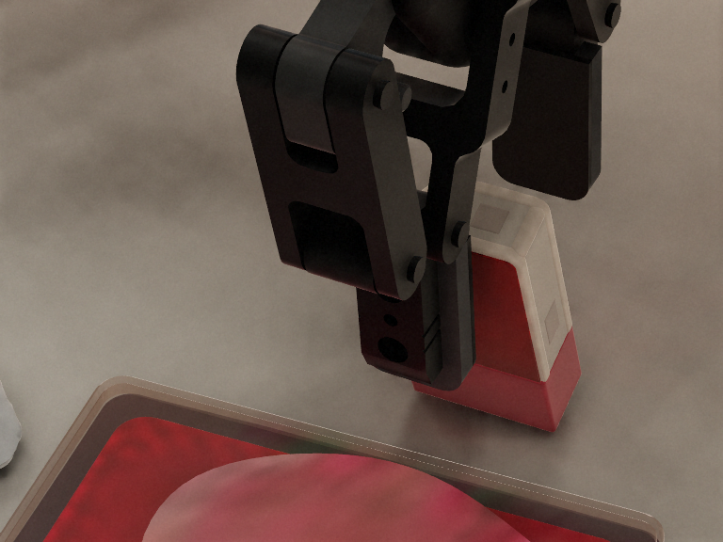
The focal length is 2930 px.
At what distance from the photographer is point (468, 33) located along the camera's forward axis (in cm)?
52.3

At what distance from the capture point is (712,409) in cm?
62.1

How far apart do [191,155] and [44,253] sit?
4.5 centimetres

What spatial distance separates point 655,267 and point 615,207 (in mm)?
22

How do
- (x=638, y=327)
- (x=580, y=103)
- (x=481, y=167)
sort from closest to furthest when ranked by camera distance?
(x=580, y=103) → (x=638, y=327) → (x=481, y=167)

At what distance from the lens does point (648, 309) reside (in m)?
0.645

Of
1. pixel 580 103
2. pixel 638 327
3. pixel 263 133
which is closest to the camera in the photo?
pixel 263 133

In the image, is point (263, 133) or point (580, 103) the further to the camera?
point (580, 103)

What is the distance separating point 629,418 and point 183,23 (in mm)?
173

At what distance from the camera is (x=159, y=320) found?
65.1 cm

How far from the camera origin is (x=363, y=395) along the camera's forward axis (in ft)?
2.067

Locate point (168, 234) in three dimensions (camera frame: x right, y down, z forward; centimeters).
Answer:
(-4.4, -0.8, 67.1)

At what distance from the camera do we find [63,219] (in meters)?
0.677

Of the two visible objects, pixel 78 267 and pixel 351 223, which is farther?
pixel 78 267

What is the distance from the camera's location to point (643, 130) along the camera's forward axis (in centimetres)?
68.8

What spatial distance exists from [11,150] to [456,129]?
0.636 ft

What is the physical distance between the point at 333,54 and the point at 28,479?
6.50 inches

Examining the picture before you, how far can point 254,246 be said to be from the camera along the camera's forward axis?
0.667 m

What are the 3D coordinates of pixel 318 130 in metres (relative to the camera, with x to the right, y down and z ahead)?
(-0.007, -0.024, 0.495)

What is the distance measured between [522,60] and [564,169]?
0.028 meters

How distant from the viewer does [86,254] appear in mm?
668

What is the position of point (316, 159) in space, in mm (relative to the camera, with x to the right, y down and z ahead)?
(-8, -19, 507)

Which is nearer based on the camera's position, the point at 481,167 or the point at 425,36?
the point at 425,36
